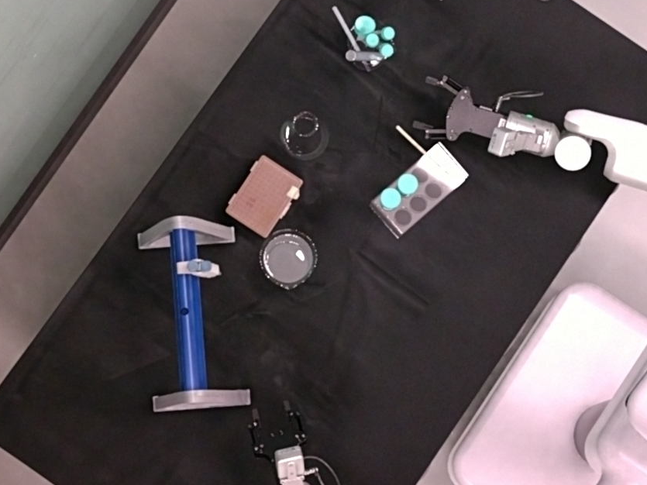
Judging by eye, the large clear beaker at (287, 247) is 3.20m from the camera.
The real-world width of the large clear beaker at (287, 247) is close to 0.09m.
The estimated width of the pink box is 0.09m.
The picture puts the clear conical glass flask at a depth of 3.20m.
